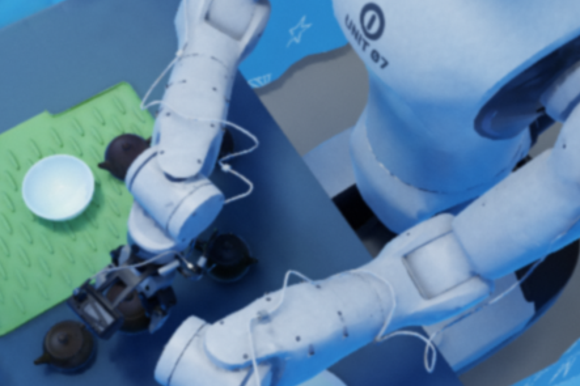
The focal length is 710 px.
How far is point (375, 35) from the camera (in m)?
0.695
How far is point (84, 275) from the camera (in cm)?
111.8
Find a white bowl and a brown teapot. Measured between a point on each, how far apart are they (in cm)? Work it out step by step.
White bowl: pixel (62, 198), depth ≈ 115.6 cm
Brown teapot: pixel (43, 359), depth ≈ 102.6 cm
Difference in the image plane ≈ 24.4 cm
Depth difference = 115.6 - 102.6 = 13.0 cm
Total distance = √(difference in the image plane² + depth difference²) = √(24.4² + 13.0²) = 27.6 cm
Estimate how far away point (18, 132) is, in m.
1.210
